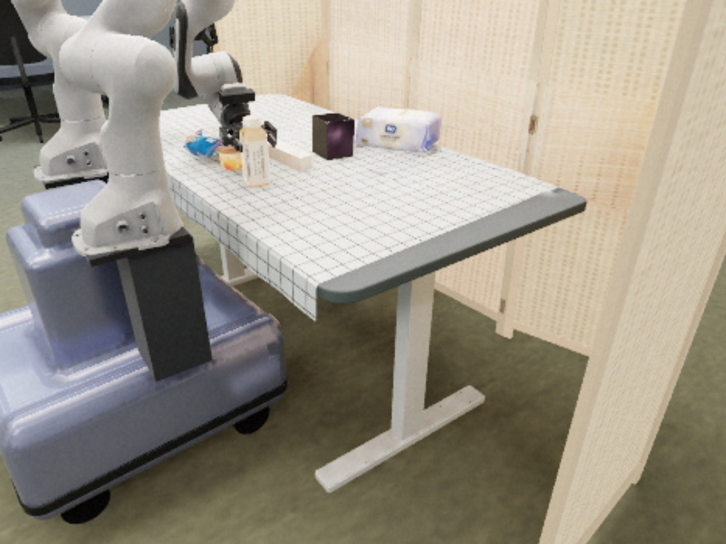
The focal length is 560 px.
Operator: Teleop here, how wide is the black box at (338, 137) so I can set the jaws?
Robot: 0.12 metres.
